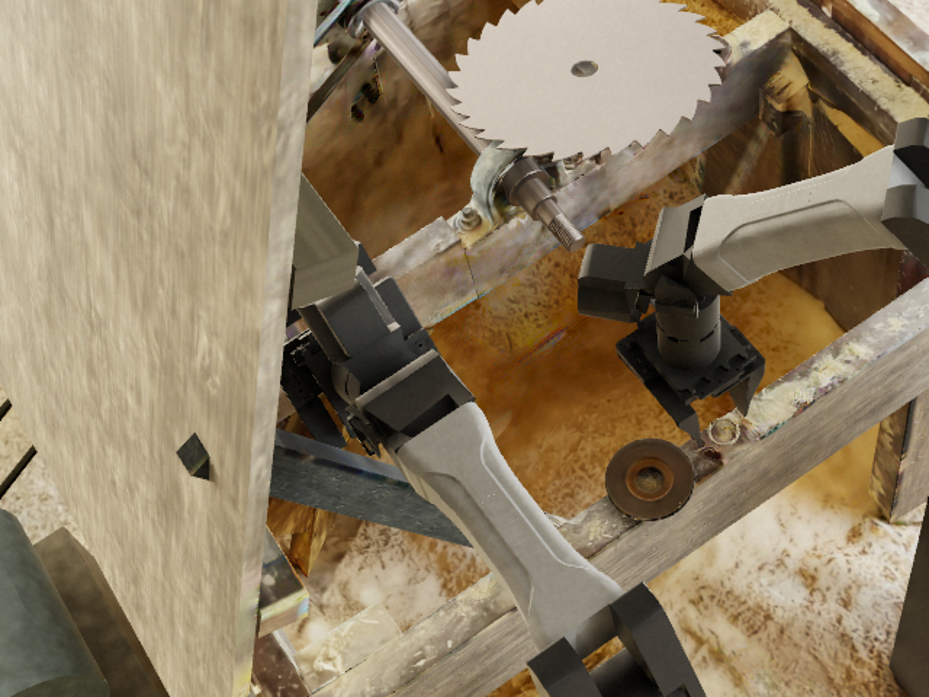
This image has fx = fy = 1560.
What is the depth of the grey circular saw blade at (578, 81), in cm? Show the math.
Actual size ≈ 29.5 cm
Edge pixels: (452, 81), (721, 81)
Size in pixels = 721 - 452 = 269 px
Distance = focal length * actual size / size in pixels = 1560 * 29.5 / 269 = 171.1 cm
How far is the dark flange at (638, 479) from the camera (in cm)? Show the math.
Actual size ≈ 8.5 cm
Edge pixels: (605, 479), (695, 479)
Size in pixels = 695 - 605 = 90 px
Distance = focal length * actual size / size in pixels = 1560 * 8.5 / 90 = 147.3 cm
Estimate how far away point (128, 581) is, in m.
1.44
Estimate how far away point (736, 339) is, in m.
1.45
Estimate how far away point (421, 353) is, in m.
1.28
